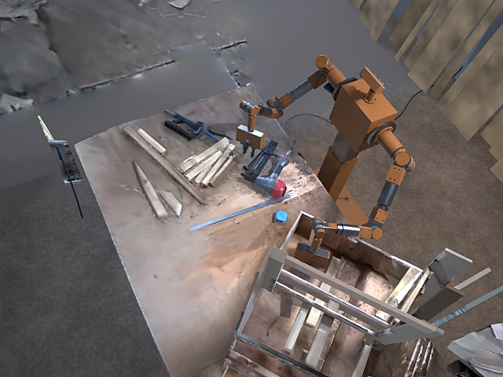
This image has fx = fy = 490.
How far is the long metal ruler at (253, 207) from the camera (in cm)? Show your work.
Real size ≈ 61.1 cm
Edge pixels: (189, 230), (289, 195)
Size in the image = √((289 − 189)² + (230 − 195)²) = 106 px
Distance from the camera = focal length × real size ÷ size in the image = 490 × 61.1 ÷ 106 = 282.4 cm
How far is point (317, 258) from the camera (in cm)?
233.7
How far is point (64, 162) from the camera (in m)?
2.640
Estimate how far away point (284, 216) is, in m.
2.717
